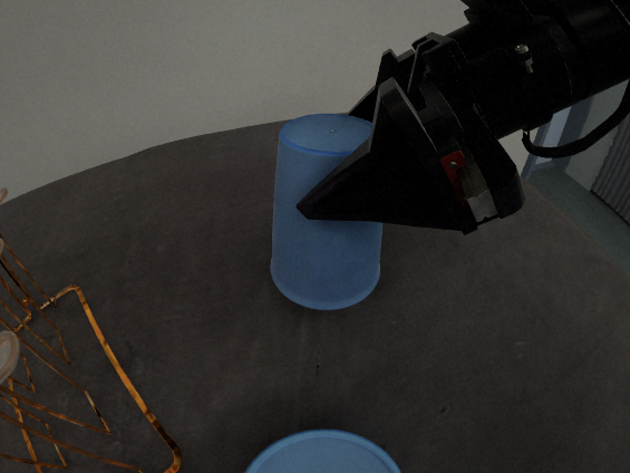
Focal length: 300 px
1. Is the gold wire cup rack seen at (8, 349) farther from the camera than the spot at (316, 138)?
no
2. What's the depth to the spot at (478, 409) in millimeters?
175 mm
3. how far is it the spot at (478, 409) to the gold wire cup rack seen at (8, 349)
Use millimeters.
276 mm
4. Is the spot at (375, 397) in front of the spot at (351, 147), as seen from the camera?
no
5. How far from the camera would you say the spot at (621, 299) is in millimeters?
232 mm
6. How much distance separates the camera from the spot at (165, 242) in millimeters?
299 mm
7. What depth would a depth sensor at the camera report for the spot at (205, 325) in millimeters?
230 mm
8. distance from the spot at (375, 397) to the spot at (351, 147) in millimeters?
170 mm
